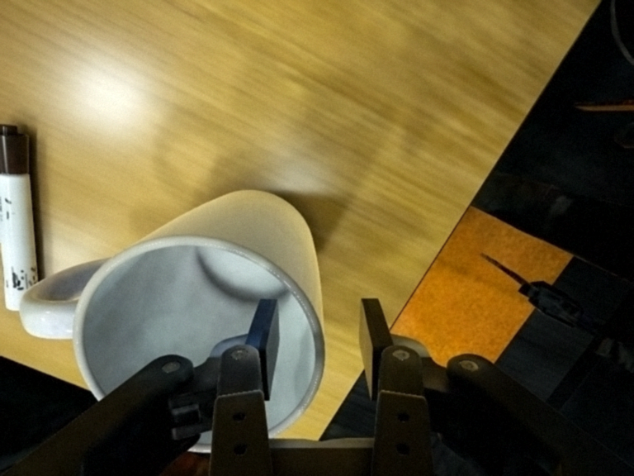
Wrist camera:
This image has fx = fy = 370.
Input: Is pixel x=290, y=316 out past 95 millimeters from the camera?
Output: Yes.
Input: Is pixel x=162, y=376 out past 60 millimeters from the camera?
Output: Yes.
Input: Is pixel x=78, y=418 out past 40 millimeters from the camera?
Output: Yes.
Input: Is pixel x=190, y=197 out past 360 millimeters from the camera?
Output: No.
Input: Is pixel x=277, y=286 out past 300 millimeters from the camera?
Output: No.
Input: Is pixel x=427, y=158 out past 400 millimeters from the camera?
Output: No.
